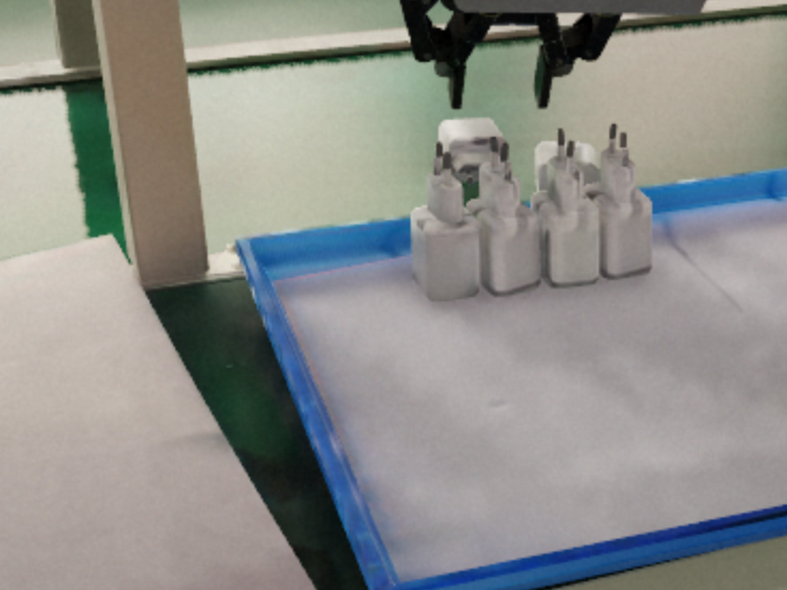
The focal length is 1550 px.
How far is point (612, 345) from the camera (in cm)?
79.6
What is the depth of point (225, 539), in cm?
63.7
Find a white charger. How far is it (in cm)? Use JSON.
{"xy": [636, 234], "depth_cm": 85.8}
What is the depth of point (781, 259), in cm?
89.8
